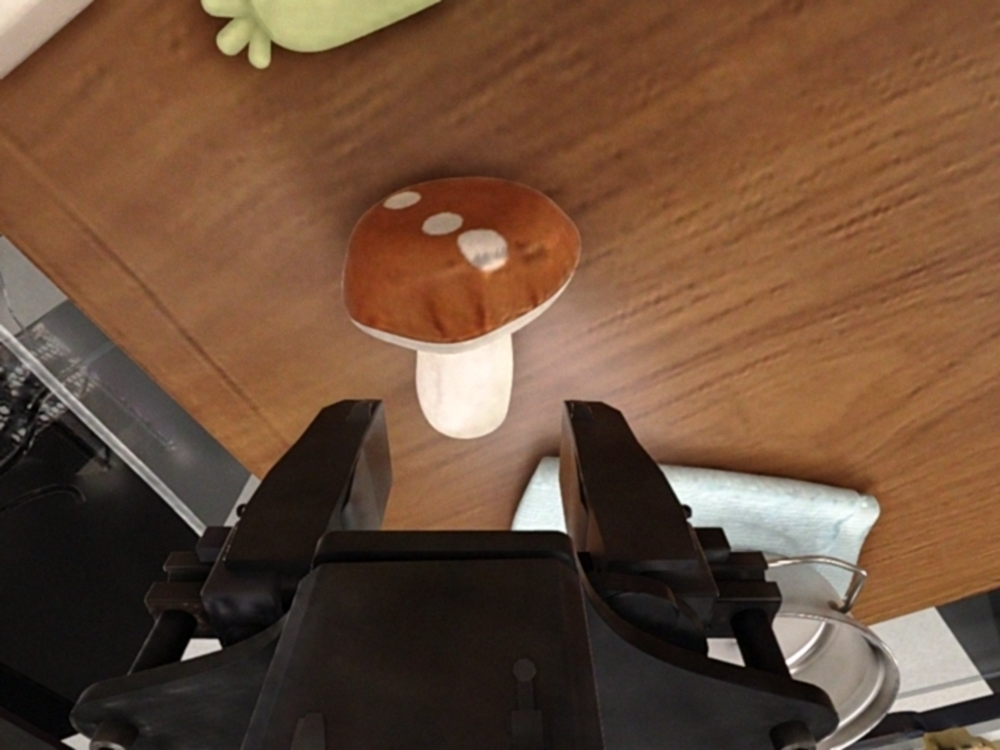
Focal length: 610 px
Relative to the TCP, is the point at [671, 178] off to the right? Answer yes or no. yes
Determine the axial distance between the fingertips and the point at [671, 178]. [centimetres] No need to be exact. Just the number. 4
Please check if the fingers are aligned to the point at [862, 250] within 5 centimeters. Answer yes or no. no
